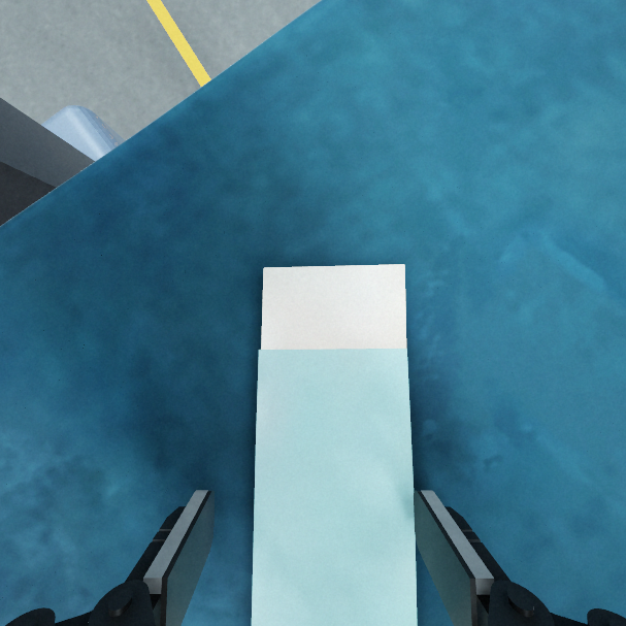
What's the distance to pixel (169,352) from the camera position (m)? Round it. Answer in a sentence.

Pixel (169,352) has a depth from the camera of 0.13 meters.

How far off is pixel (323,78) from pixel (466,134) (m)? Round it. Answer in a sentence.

The estimated distance from pixel (323,78) to pixel (466,134) is 0.08 meters.

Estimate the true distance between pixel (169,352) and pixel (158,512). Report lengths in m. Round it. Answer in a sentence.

Pixel (158,512) lies at a distance from pixel (169,352) of about 0.07 meters.

